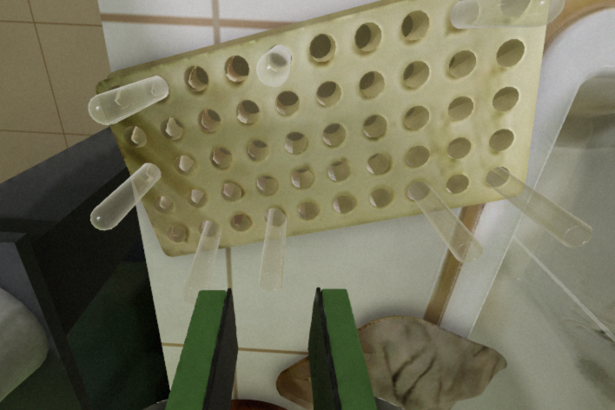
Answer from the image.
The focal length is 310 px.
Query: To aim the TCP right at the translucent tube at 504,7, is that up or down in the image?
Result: Up.
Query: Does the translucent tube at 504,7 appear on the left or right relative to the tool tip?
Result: Right.
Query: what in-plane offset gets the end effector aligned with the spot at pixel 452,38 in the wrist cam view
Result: Right 3.2 in and up 2.9 in.
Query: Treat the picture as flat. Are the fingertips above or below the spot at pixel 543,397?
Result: Above.
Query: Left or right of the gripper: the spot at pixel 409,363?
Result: Right.
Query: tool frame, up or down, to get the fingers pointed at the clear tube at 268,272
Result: Down.
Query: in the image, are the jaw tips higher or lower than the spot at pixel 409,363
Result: Higher.
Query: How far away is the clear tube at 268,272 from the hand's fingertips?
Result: Roughly 1.9 in.
